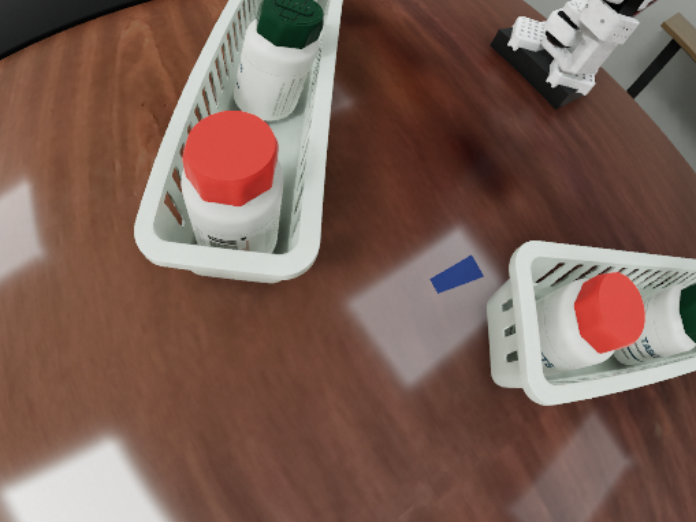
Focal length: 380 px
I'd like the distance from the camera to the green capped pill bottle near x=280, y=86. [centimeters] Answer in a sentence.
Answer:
Relative to the camera, the green capped pill bottle near x=280, y=86 sits at a depth of 20.1 centimetres.
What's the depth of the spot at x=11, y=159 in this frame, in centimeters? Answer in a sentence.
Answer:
Relative to the camera, the spot at x=11, y=159 sits at a depth of 19.1 centimetres.
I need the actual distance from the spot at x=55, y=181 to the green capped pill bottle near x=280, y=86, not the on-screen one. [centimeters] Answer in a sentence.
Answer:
The spot at x=55, y=181 and the green capped pill bottle near x=280, y=86 sit about 16.6 centimetres from each other.
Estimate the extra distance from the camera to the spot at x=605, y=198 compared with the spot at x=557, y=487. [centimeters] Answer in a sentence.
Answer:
Measured from the camera, the spot at x=605, y=198 sits behind the spot at x=557, y=487 by 9.5 centimetres.
